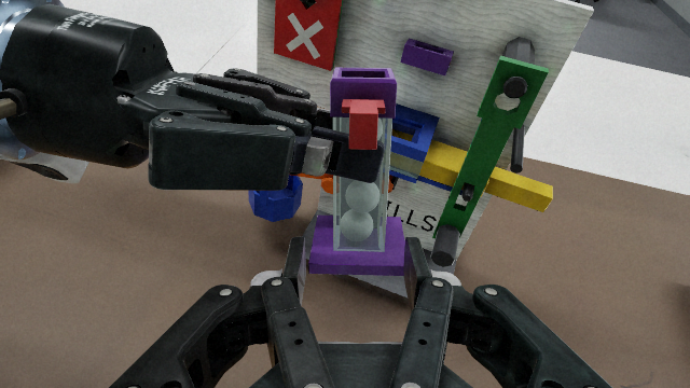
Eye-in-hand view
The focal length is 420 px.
**Question:** Q: distance between the lever at (x=488, y=153) and the slide at (x=529, y=190) in cm? Format: JSON
**Answer:** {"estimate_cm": 6.5}

**Question:** Is the spot at pixel (x=247, y=313) less than 20 cm out from the lens? Format: JSON
**Answer:** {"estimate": true}

**Question:** How far is the tag at (x=319, y=41) away from the spot at pixel (x=1, y=201) in cm? Format: JSON
**Answer:** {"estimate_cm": 45.2}

**Question:** what is distance of the slide at (x=529, y=190) to the camera
I need it in cm. Format: JSON
**Answer:** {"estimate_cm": 39.3}

